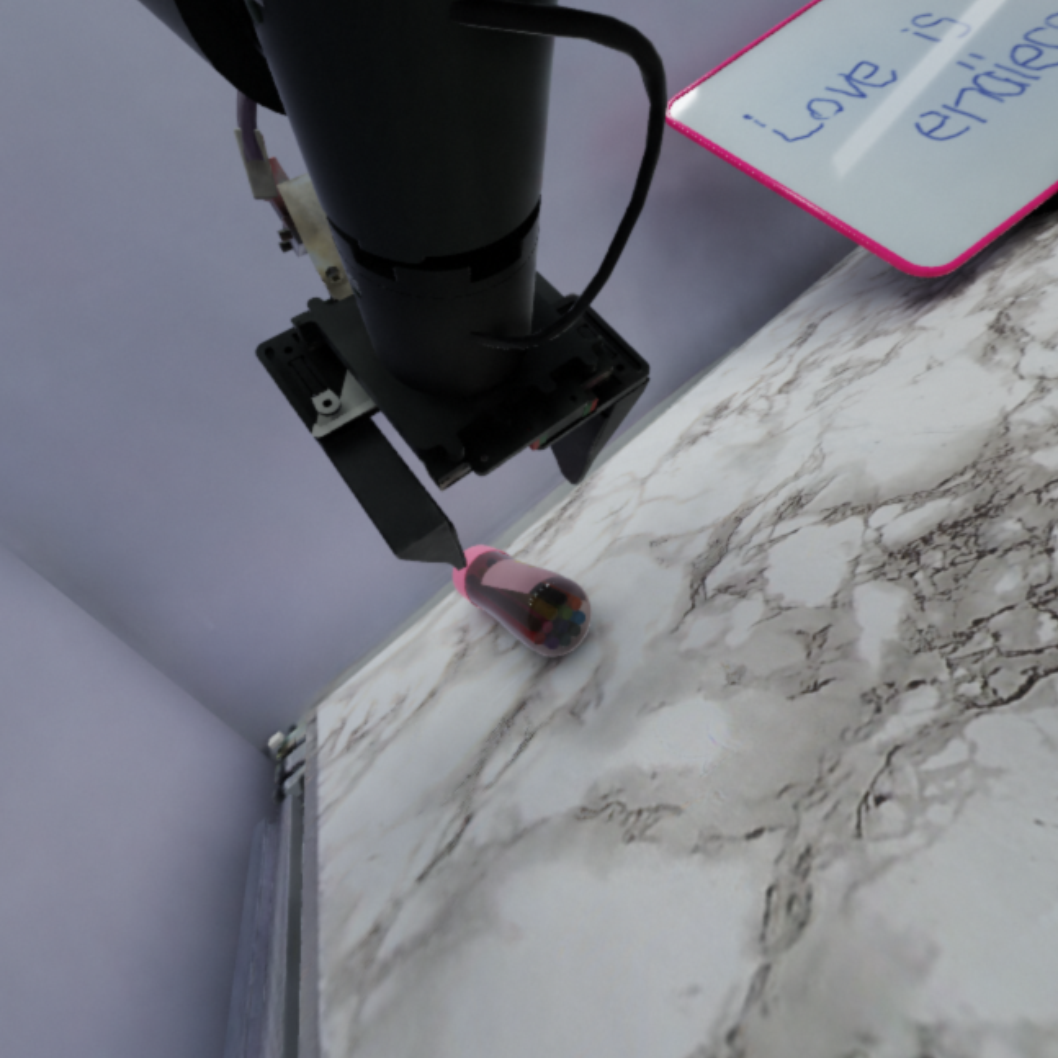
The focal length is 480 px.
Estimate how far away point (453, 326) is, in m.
0.131
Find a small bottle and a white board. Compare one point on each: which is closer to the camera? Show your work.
Small bottle: pixel (548, 618), depth ~ 25.2 cm
White board: pixel (924, 33), depth ~ 43.4 cm
Depths: 25.2 < 43.4
Answer: small bottle
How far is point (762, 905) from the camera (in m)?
0.131
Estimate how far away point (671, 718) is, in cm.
19.4
